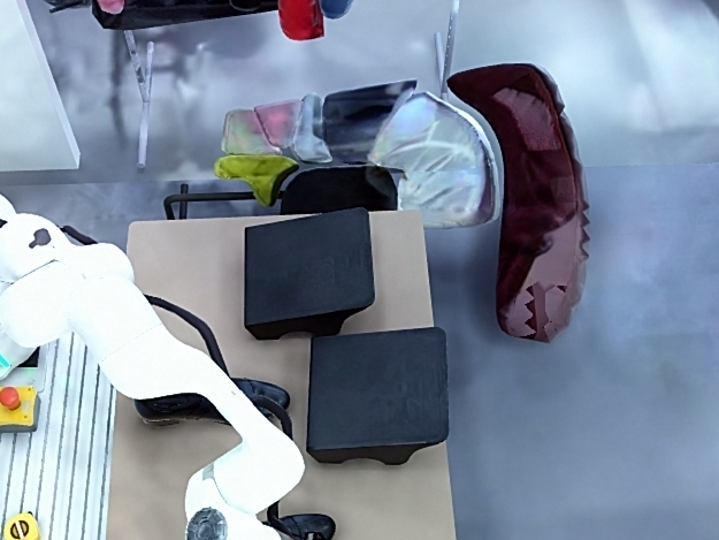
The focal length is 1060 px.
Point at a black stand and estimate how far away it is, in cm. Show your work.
Position in the image: (405, 393)
Edges: (308, 399), (448, 394)
Size in the image = sqrt((448 - 308)^2 + (399 - 394)^2) = 140 px
Real size ≈ 25.0 cm
Depth = focal length * real size / size in the image = 1060 * 25.0 / 140 = 189.3 cm
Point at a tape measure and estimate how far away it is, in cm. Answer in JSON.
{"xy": [23, 529], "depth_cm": 194.2}
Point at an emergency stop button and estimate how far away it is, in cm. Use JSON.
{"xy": [22, 402], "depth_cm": 204.2}
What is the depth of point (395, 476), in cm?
187.6
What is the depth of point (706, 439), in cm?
281.7
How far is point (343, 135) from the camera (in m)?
2.811
